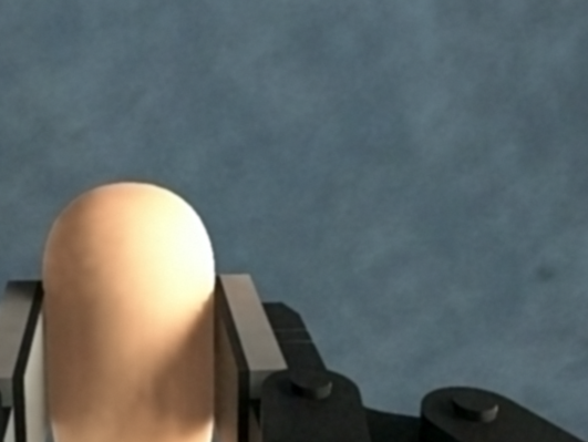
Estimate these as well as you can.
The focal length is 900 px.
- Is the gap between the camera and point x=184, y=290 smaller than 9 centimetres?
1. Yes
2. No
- 2
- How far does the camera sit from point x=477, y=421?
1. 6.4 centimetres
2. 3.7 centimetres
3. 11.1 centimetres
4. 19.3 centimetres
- 3
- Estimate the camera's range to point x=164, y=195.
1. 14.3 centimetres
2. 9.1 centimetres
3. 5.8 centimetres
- 1
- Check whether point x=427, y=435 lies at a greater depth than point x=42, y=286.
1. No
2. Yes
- 1
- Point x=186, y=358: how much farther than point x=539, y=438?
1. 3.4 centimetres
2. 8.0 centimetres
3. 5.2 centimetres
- 1
